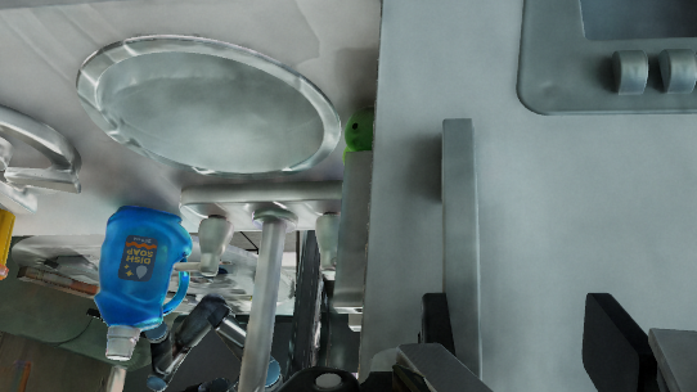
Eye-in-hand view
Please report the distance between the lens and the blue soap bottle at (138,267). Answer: 517 mm.
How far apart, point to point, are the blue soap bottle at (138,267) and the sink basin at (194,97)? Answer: 158 mm.
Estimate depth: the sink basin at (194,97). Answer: 460 mm.
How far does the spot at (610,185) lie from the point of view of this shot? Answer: 206 mm.
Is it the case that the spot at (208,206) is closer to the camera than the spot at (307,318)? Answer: Yes.
